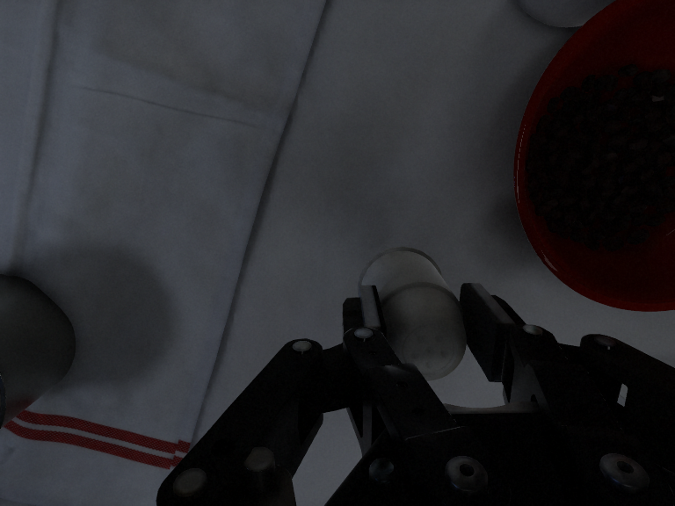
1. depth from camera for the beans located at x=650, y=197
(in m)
Approx. 0.251m
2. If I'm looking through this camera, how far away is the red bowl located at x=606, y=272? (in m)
Approx. 0.238m
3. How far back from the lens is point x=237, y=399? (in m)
Approx. 0.095m
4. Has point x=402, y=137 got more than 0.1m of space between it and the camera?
Yes
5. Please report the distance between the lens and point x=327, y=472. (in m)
Approx. 0.309m
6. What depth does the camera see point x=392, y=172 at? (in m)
Approx. 0.258m
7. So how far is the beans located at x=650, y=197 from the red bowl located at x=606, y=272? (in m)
Approx. 0.060m
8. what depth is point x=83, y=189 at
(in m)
Approx. 0.250m
